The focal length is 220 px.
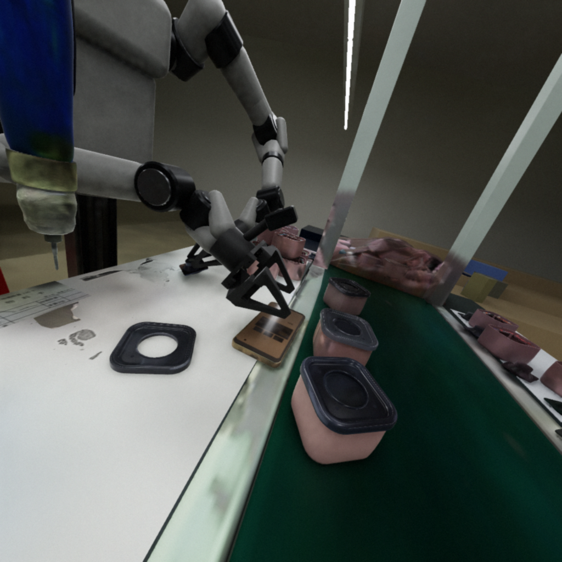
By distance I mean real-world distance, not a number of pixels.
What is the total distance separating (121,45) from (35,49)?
0.430 m

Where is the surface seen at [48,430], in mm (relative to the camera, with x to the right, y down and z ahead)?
(-194, 125, 185)

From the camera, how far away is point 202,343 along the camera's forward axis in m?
0.324

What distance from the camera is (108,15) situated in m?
0.393

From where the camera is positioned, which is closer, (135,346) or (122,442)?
(122,442)

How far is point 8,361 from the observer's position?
0.746 ft

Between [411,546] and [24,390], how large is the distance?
1.207 feet

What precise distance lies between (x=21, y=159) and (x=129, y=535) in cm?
27.5

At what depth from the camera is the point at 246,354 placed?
1.067ft

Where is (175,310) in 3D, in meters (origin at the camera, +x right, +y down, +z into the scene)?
(-0.179, 0.051, 0.377)

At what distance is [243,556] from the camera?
0.156m

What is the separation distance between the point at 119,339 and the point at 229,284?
0.516ft

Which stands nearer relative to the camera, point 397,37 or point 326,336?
point 326,336

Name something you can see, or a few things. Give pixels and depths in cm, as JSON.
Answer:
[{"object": "pink housing", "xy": [503, 341], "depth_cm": 53.4}, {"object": "pink speaker", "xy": [333, 410], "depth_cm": 21.2}, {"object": "phone", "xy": [276, 337], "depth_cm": 36.7}]

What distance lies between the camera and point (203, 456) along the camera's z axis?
197 mm

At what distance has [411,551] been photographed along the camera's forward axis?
181mm

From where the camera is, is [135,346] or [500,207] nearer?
[135,346]

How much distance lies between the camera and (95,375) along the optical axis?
0.784 feet
